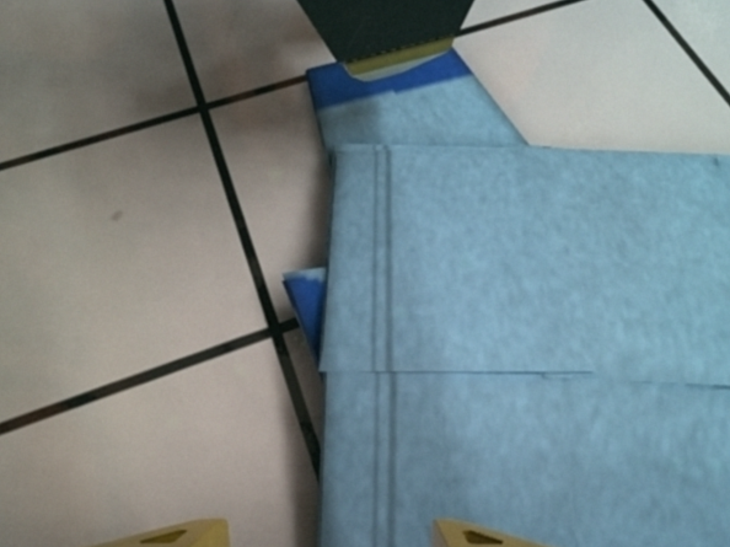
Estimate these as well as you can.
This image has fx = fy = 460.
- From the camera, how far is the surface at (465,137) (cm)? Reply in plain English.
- Looking through the camera, the surface at (465,137) is about 17.7 centimeters away.
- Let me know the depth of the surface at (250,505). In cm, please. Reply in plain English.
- The depth of the surface at (250,505) is 13.0 centimeters.
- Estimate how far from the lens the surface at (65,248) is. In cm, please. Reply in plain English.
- In camera coordinates, the surface at (65,248) has a depth of 16.5 centimeters.
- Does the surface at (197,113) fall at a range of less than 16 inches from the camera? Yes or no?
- yes
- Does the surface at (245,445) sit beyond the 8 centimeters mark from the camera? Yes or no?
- yes
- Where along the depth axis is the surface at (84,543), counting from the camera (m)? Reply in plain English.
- The surface at (84,543) lies at roughly 0.127 meters from the camera.
